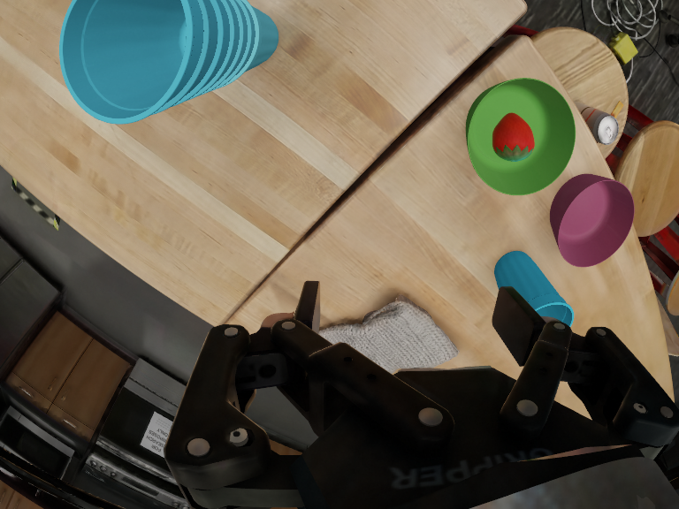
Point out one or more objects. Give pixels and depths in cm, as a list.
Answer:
- red toy fruit (505,136): 29.3 cm
- light blue cup (218,58): 14.3 cm
- magenta bowl (583,224): 37.4 cm

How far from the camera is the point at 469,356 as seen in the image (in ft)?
1.737

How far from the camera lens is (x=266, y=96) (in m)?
0.321

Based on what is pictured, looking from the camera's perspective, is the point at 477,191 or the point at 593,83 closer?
the point at 477,191

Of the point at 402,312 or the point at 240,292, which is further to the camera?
the point at 240,292

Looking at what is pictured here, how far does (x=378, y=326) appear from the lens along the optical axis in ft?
1.484

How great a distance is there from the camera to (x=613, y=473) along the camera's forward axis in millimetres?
29

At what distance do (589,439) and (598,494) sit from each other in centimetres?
5.1

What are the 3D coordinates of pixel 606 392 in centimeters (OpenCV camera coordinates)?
(9.4, 4.9, 8.9)

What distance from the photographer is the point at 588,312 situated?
46.9 centimetres

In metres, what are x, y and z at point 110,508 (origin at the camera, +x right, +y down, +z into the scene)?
(-0.095, 0.106, 0.093)

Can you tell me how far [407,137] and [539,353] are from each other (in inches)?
11.90

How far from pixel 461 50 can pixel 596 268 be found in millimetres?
371

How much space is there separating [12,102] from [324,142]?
0.469 metres

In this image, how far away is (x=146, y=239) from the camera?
0.427m

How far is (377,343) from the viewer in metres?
0.472

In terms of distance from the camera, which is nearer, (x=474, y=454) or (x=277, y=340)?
(x=474, y=454)

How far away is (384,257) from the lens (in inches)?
16.76
